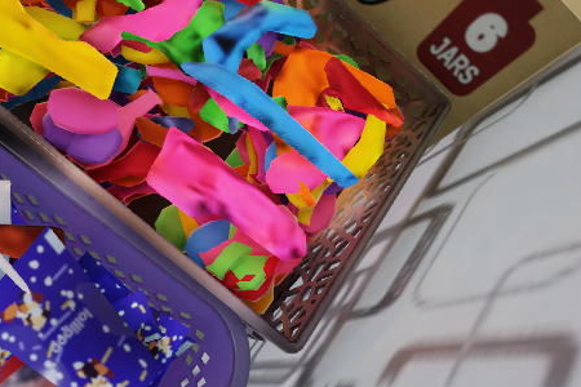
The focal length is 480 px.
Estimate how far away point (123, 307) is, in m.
0.18
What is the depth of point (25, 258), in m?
0.17
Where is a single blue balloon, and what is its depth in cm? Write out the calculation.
Location: (245, 92)
Opposite edges: (200, 63), (358, 180)
Size in the image = sqrt((358 - 200)^2 + (180 - 63)^2) = 197 px
Physical size: about 10.1 cm
Distance from the camera = focal length * physical size / size in the image = 480 * 10.1 / 197 = 24.6 cm
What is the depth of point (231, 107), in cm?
24.8
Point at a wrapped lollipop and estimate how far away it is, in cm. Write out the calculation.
Location: (79, 332)
Opposite edges: (8, 350), (75, 260)
Size in the image = sqrt((75 - 8)^2 + (350 - 260)^2) = 112 px
Physical size: about 3.6 cm
Distance from the camera = focal length * physical size / size in the image = 480 * 3.6 / 112 = 15.4 cm
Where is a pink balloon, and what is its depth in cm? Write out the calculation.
Location: (186, 178)
Opposite edges: (160, 153), (299, 257)
Size in the image = sqrt((299 - 160)^2 + (257 - 153)^2) = 174 px
Physical size: about 8.1 cm
Distance from the camera = focal length * physical size / size in the image = 480 * 8.1 / 174 = 22.3 cm
